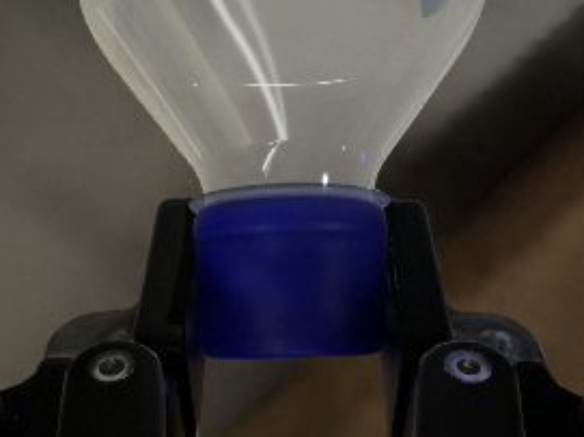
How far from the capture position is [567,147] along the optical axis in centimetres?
23.4

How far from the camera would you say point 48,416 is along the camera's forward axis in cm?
10.2

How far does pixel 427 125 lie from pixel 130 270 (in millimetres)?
88

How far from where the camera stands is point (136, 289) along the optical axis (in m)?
0.202

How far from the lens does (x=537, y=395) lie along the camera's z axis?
106 millimetres

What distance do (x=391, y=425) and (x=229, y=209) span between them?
0.038 meters

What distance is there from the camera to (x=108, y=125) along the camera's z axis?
196 millimetres

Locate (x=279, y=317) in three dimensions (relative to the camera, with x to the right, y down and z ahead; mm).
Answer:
(-2, 14, 117)

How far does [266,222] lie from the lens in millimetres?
119

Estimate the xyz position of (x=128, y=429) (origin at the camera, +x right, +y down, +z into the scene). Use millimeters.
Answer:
(-18, 23, 93)

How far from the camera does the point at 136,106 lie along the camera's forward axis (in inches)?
7.80

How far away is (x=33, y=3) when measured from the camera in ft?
0.615

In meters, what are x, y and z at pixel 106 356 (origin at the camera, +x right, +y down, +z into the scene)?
(-0.022, 0.017, 0.103)

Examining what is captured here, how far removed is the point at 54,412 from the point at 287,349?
0.032 meters

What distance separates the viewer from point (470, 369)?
10.2 centimetres
